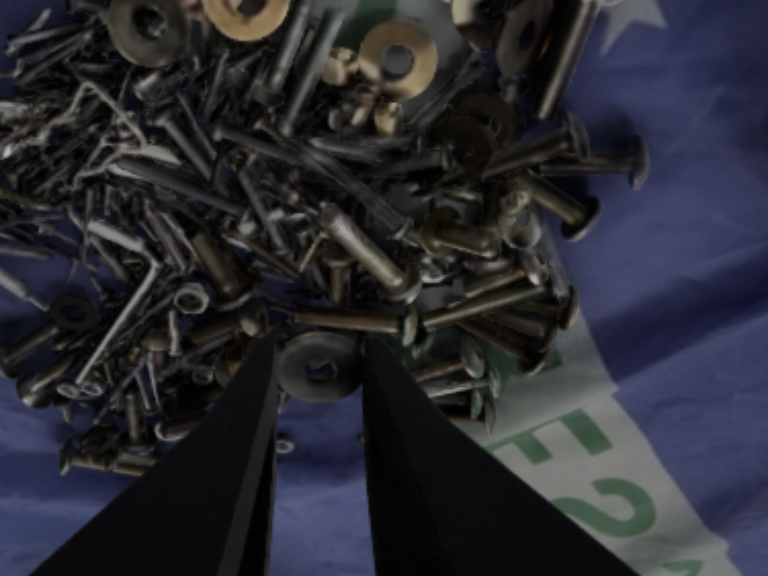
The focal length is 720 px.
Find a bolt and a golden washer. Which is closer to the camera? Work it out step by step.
Bolt: at (400, 285), depth ≈ 17.9 cm
Golden washer: at (416, 37), depth ≈ 14.7 cm
Compare the depths: 14.7 < 17.9
Closer to the camera: golden washer
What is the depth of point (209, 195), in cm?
17.0
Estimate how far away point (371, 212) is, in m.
0.166
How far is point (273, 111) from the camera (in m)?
0.158
